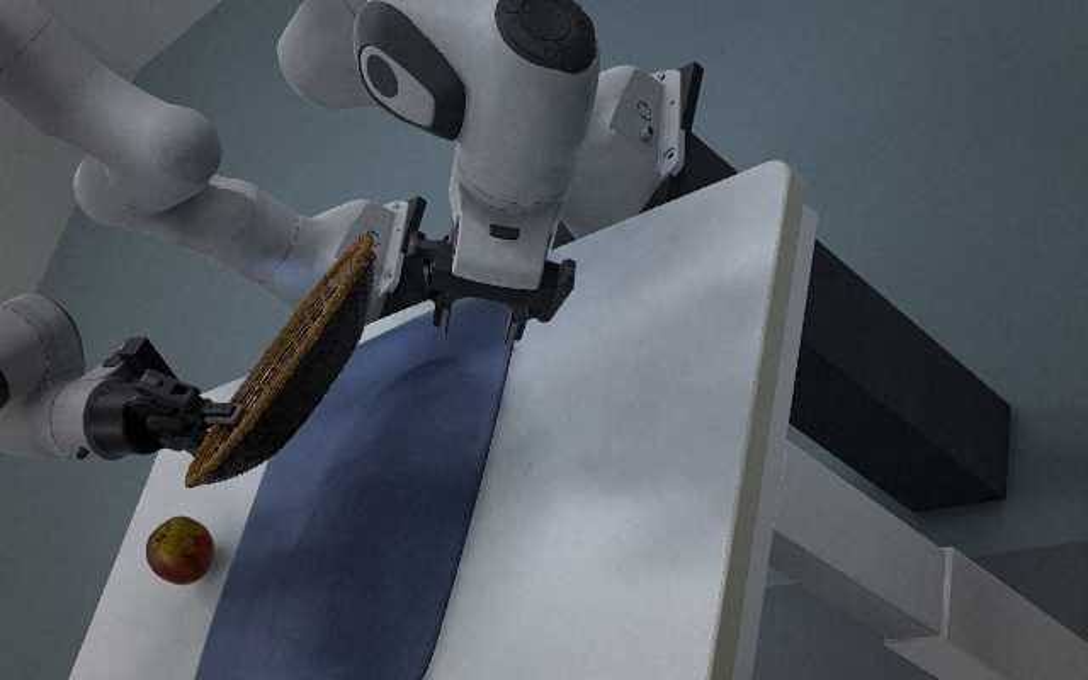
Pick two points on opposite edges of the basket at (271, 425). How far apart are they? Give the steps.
Real span ≈ 24.0 cm
Edges: (216, 482), (373, 263)
Apparent span = √((373 − 216)² + (482 − 263)²) = 269 px
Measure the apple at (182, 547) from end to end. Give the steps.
Real span ≈ 7.8 cm
Edges: (162, 579), (200, 522)
Apparent span = √((200 − 162)² + (579 − 522)²) = 69 px
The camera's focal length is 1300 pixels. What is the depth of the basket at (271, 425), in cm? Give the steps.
Distance = focal length × real span / apparent span = 1300 × 24.0 / 269 = 116.0 cm
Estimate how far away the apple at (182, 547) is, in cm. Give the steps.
Distance = focal length × real span / apparent span = 1300 × 7.8 / 69 = 147.0 cm
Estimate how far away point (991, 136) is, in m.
2.060
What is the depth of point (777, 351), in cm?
104.7
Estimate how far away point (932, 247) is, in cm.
203.8
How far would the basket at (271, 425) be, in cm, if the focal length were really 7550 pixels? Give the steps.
Distance = focal length × real span / apparent span = 7550 × 24.0 / 269 = 673.6 cm
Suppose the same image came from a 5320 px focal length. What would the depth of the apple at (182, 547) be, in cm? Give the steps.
Distance = focal length × real span / apparent span = 5320 × 7.8 / 69 = 601.4 cm
